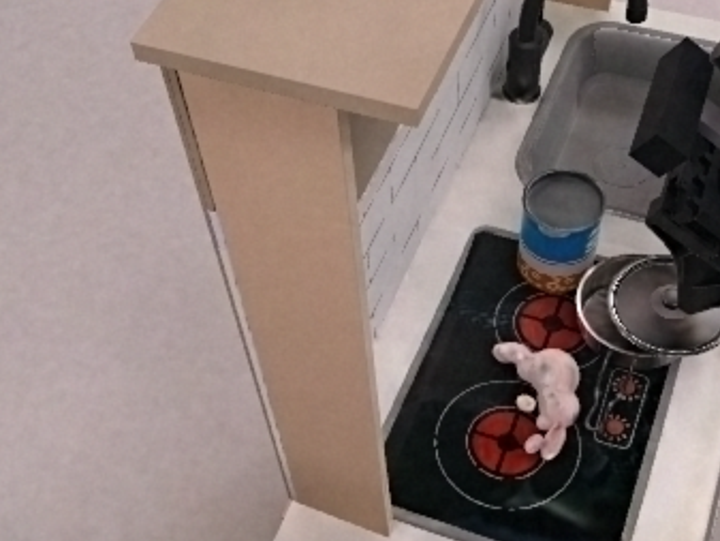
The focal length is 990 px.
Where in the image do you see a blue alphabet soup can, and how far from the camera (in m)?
(535, 249), 0.780 m

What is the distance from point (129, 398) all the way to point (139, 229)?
35.3 centimetres

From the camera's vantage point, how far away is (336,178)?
40.0cm

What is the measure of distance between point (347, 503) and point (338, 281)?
0.875 feet

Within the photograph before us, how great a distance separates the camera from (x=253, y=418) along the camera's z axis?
154.2 centimetres

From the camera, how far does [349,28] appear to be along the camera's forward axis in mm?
366

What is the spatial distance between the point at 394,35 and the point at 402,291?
47.7cm

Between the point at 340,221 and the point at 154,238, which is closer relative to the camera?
the point at 340,221

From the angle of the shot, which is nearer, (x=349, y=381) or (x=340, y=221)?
(x=340, y=221)

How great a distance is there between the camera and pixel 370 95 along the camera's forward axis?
0.344 meters

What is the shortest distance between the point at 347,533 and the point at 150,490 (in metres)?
0.847

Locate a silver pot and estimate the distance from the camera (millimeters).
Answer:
(597,287), 808 millimeters

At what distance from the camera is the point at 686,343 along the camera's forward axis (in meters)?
0.737

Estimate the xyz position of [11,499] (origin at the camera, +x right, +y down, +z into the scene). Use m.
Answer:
(-0.524, 0.345, 1.485)

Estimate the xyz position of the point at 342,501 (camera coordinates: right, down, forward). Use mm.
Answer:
(-12, 159, 676)

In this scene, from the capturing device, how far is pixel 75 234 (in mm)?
1800

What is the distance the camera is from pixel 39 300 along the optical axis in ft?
5.621

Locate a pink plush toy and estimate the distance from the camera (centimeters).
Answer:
(552, 373), 73.1 centimeters

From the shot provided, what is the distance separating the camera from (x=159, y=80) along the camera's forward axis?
203.8 centimetres
